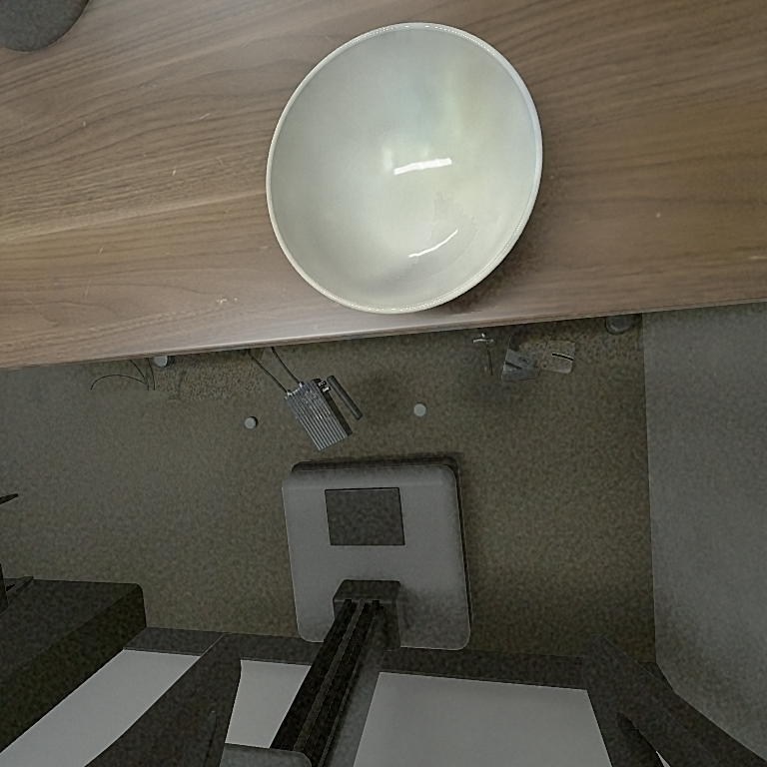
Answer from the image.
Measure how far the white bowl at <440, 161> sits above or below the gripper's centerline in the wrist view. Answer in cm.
up by 16 cm
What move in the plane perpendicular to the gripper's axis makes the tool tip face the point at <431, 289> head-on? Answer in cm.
right by 2 cm; up by 8 cm
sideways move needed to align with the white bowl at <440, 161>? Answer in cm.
right by 3 cm
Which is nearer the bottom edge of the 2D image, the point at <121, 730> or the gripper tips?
the point at <121, 730>
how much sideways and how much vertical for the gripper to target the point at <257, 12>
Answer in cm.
left by 10 cm; up by 27 cm
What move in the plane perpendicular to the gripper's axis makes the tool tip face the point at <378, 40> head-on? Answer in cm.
left by 1 cm; up by 21 cm
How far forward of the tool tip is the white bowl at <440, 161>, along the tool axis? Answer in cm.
20 cm
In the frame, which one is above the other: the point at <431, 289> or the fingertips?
the point at <431, 289>
